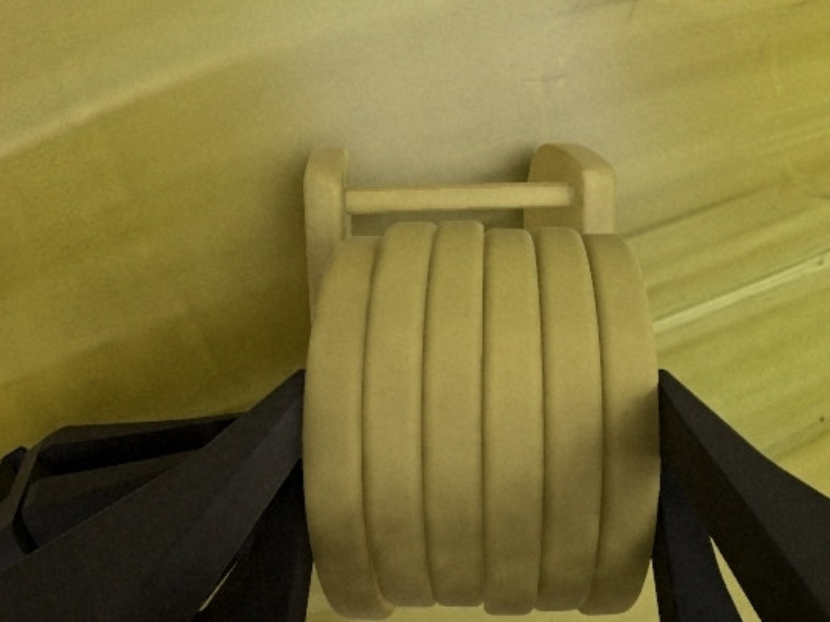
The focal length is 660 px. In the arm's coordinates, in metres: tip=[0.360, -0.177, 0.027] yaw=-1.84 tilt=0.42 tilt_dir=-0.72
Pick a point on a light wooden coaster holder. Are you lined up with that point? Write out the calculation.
Light wooden coaster holder: pixel (575, 173)
Where the gripper would land: (477, 389)
Error right in the picture: about 0.036 m
Error up in the picture: about 0.033 m
Picture right, in the arm's axes = (cos(yaw), sin(yaw)) = (cos(-1.84), sin(-1.84)) = (-0.266, -0.964)
Picture up, in the arm's axes = (-sin(yaw), cos(yaw)) = (0.964, -0.266)
Move = error right * picture right + error up * picture up = 0.036 * (-0.266, -0.964) + 0.033 * (0.964, -0.266) = (0.022, -0.043) m
Target = tip + move = (0.360, -0.177) + (0.022, -0.043) = (0.382, -0.220) m
Distance to move = sqrt(0.022^2 + (-0.043)^2) = 0.048 m
Lined up (within 0.02 m)? 0.048 >= 0.02, so no
